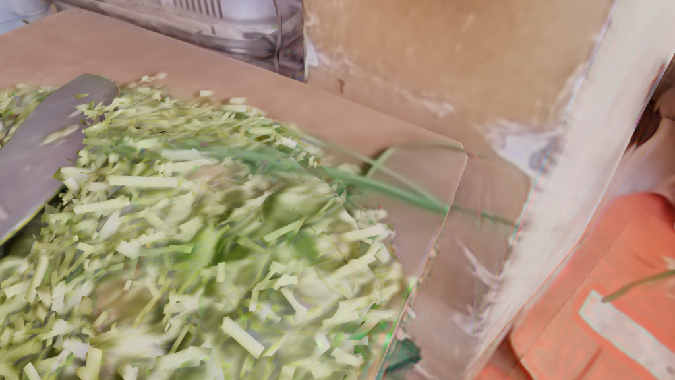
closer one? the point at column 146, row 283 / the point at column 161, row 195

Of the point at column 146, row 283 and the point at column 161, row 195, the shallower in depth is the point at column 146, row 283.

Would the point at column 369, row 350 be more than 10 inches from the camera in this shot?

No

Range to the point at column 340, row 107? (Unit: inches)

Measured from the camera, the point at column 340, row 107 is 14.2 inches away.

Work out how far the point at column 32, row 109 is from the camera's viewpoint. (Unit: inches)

The point at column 32, row 109 is at a depth of 12.9 inches.

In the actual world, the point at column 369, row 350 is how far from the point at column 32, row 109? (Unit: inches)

The actual distance between the point at column 369, row 350 and the point at column 32, row 109 is close to 11.4 inches.

